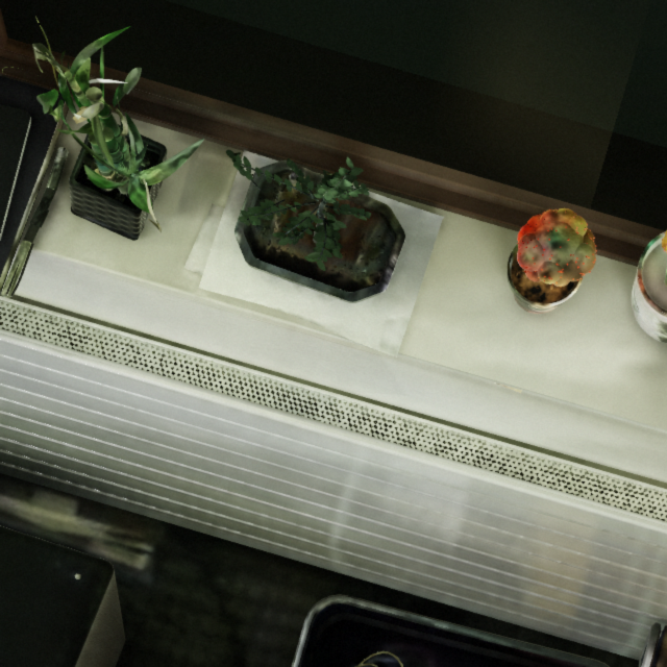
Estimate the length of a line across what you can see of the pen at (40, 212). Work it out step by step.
Real size ~ 14.0 cm
Edge pixels: (7, 297), (65, 149)
Size in pixels = sqrt((65 - 7)**2 + (297 - 149)**2) = 159 px
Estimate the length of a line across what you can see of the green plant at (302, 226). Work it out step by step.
Real size ~ 14.3 cm
Edge pixels: (236, 223), (405, 233)
Size in pixels = sqrt((405 - 236)**2 + (233 - 223)**2) = 169 px
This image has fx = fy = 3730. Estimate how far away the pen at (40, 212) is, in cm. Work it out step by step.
Depth = focal length * real size / size in pixels = 3730 * 14.0 / 159 = 328.4 cm
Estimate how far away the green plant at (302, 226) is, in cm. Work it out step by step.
Depth = focal length * real size / size in pixels = 3730 * 14.3 / 169 = 315.6 cm
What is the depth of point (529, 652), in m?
4.136
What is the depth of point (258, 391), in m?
3.380
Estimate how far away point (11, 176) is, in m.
3.200
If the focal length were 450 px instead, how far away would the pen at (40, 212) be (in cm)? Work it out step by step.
Depth = focal length * real size / size in pixels = 450 * 14.0 / 159 = 39.6 cm
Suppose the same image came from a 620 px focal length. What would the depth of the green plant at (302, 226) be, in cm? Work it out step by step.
Depth = focal length * real size / size in pixels = 620 * 14.3 / 169 = 52.5 cm
